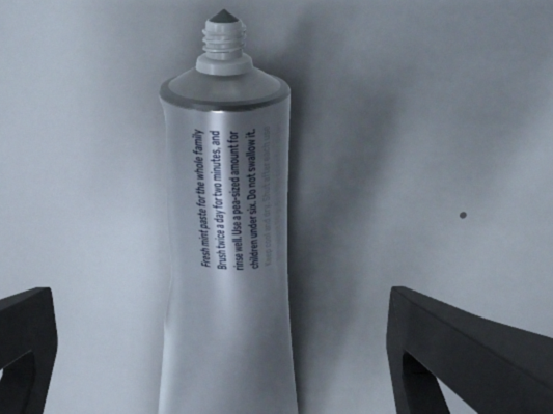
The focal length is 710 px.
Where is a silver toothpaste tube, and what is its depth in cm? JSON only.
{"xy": [213, 116], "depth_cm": 16.8}
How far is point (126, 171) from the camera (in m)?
0.21
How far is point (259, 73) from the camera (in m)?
0.18
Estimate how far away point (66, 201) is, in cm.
21.5
